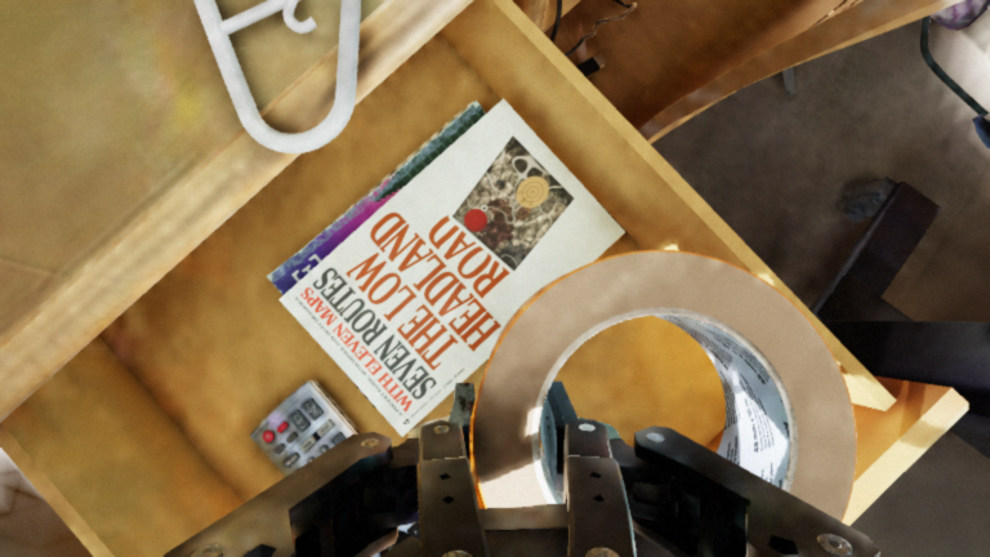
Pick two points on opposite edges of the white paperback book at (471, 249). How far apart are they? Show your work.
True size ≈ 17.4 cm
Edges: (341, 367), (564, 166)
Size in the image = √((564 − 341)² + (367 − 166)²) = 300 px
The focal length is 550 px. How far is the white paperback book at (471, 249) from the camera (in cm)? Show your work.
Distance = focal length × true size / size in the image = 550 × 17.4 / 300 = 31.9 cm
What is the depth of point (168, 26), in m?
0.209
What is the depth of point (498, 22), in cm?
28.1
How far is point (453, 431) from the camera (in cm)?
15.1
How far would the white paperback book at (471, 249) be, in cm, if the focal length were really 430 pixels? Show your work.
Distance = focal length × true size / size in the image = 430 × 17.4 / 300 = 24.9 cm
